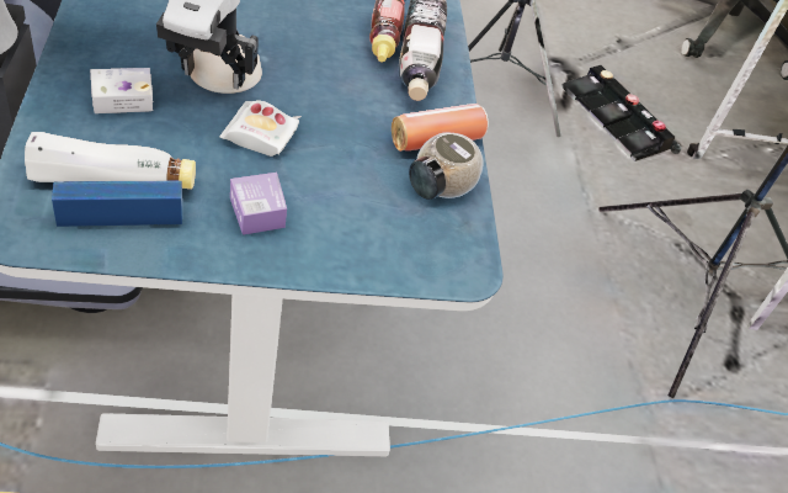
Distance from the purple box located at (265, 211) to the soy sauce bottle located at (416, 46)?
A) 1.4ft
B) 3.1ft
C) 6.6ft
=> A)
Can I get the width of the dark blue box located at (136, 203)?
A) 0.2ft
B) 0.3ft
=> A)
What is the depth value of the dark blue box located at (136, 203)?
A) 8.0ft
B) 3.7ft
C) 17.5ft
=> B)
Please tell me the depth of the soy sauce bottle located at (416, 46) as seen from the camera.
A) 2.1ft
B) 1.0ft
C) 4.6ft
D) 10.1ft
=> C)
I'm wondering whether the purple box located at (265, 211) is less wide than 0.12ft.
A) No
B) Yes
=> A)
